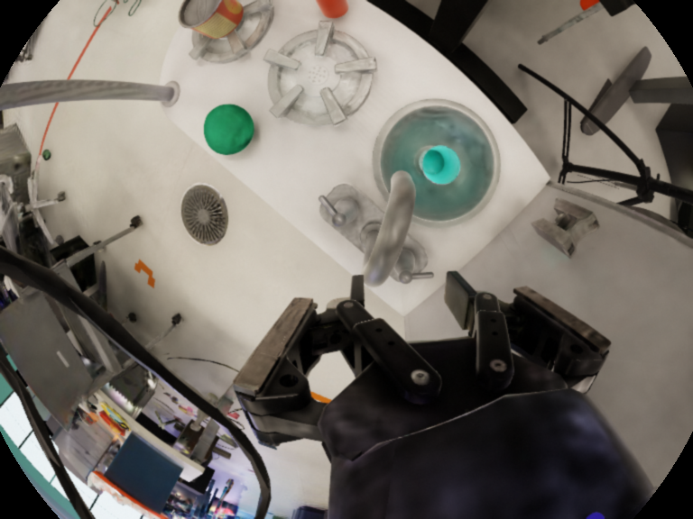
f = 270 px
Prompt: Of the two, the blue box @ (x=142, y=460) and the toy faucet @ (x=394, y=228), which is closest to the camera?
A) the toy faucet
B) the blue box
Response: A

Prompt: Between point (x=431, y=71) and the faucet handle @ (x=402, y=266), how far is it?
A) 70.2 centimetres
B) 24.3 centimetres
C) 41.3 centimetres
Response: B

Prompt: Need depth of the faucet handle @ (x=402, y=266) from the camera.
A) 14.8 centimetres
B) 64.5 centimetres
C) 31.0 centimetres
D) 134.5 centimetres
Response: C

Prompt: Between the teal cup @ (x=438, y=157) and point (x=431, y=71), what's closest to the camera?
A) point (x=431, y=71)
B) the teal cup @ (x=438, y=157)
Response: A

